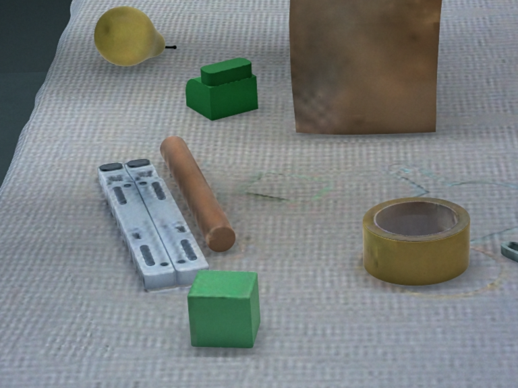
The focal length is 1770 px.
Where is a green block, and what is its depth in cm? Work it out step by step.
Location: (221, 98)
Opposite edges: (214, 63), (227, 117)
Apparent size = √((227 − 214)² + (117 − 63)²) = 56 px
Real size ≈ 6.3 cm
Distance from the camera = focal length × real size ÷ apparent size = 1770 × 6.3 ÷ 56 = 199.1 cm
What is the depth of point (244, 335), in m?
1.520
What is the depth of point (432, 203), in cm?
167.2
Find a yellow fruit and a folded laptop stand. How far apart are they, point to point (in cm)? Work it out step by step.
Yellow fruit: at (127, 25), depth ≈ 215.9 cm
Folded laptop stand: at (152, 250), depth ≈ 167.9 cm
Gap in the image plane ≈ 26.7 cm
Depth gap = 215.9 − 167.9 = 48.0 cm
Straight-line distance = √(gap in the image plane² + depth gap²) = √(26.7² + 48.0²) = 54.9 cm
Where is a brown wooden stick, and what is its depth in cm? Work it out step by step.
Location: (214, 214)
Opposite edges: (184, 200), (209, 187)
Apparent size = √((209 − 184)² + (200 − 187)²) = 28 px
Real size ≈ 2.8 cm
Distance from the camera = focal length × real size ÷ apparent size = 1770 × 2.8 ÷ 28 = 177.0 cm
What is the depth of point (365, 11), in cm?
189.7
